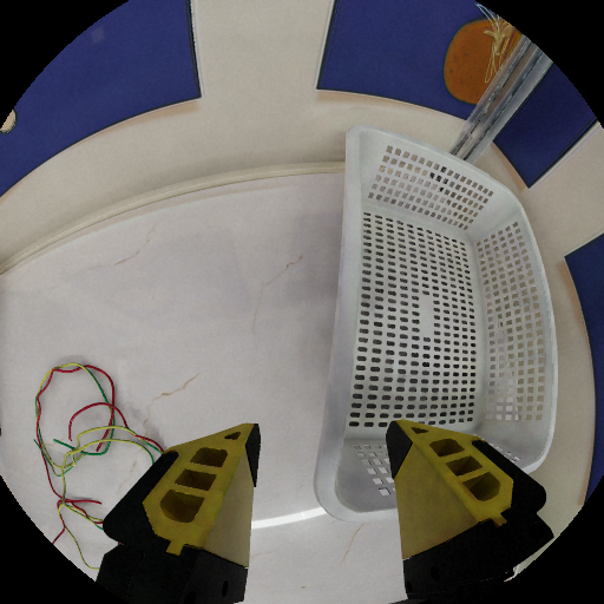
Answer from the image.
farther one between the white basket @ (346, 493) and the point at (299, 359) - The point at (299, 359)
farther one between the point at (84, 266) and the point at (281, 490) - The point at (84, 266)
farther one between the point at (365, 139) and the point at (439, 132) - The point at (439, 132)
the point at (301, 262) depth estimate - 26.1cm
